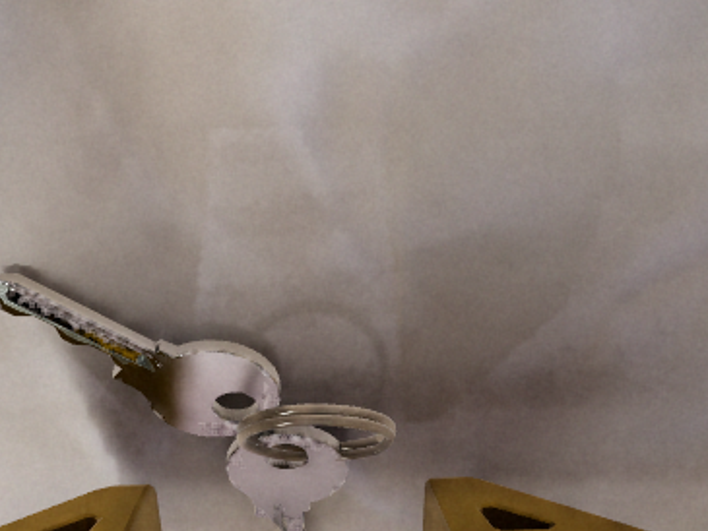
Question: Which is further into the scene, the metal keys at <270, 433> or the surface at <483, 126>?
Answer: metal keys at <270, 433>

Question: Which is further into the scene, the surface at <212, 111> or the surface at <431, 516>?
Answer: surface at <431, 516>

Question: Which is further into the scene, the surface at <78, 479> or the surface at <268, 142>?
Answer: surface at <78, 479>

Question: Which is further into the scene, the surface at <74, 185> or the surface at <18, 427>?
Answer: surface at <18, 427>

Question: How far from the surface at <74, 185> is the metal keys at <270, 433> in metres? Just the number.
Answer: 0.03

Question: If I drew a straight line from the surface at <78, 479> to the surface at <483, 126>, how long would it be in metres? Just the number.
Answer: 0.06

